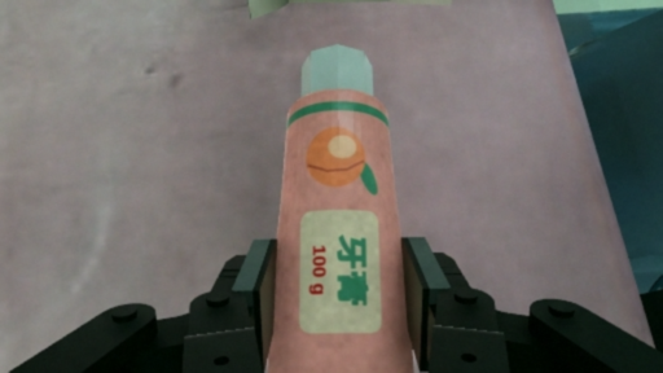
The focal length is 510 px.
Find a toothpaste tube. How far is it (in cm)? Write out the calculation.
Location: (337, 136)
Edges: (279, 208), (397, 208)
Apparent size = 397 - 279 = 118 px
Actual size ~ 3.6 cm
Depth = focal length * actual size / apparent size = 510 * 3.6 / 118 = 15.6 cm
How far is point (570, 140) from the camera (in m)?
0.342
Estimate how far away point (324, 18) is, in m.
0.376
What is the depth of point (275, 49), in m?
0.368
